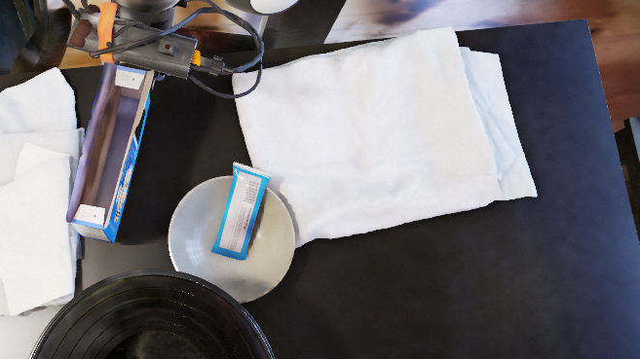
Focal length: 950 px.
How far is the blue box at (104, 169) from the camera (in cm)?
115.1
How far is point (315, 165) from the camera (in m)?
1.31
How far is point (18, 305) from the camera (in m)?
1.22
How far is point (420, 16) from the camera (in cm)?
220.9
